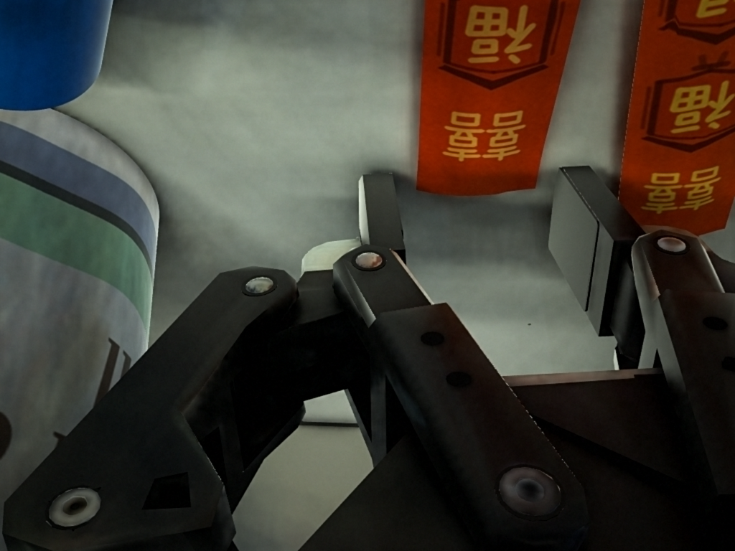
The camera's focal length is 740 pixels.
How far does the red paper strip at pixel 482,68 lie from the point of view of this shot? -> 13.6 cm
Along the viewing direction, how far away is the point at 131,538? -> 7.6 cm
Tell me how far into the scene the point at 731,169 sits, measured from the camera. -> 15.9 cm
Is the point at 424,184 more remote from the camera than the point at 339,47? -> Yes
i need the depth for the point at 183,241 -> 19.0 cm
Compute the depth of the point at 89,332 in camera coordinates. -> 13.3 cm
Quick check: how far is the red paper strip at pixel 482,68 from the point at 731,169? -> 6.3 cm
